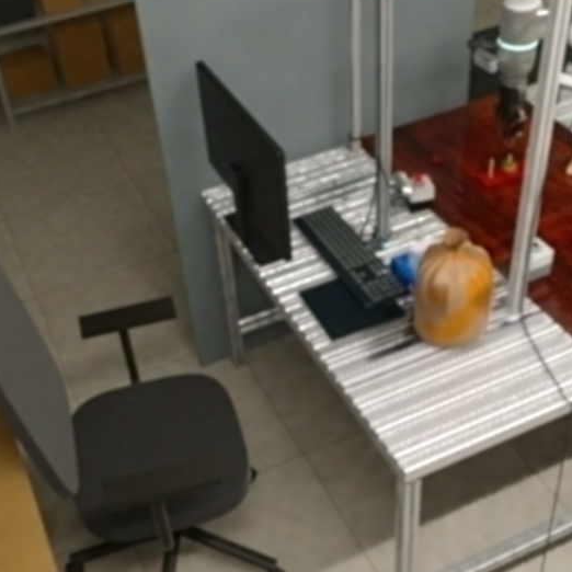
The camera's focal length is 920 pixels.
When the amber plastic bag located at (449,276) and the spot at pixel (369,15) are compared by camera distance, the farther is the spot at pixel (369,15).
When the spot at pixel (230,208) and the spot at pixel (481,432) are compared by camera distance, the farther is the spot at pixel (230,208).
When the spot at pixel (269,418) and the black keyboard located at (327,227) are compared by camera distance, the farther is the spot at pixel (269,418).
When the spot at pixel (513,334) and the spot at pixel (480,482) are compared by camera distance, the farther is the spot at pixel (480,482).
